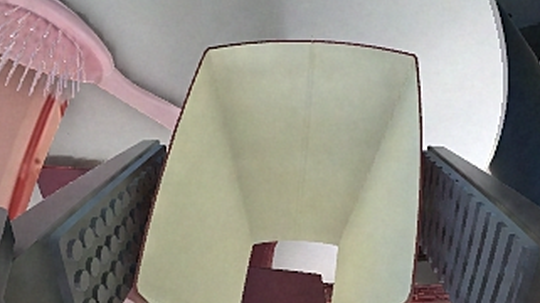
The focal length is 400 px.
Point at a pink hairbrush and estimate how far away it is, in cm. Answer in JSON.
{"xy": [36, 32], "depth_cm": 16.7}
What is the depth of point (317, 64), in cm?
9.6
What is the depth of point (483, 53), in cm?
20.6
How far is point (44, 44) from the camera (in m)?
0.17
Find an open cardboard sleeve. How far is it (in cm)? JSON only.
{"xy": [263, 145], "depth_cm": 13.2}
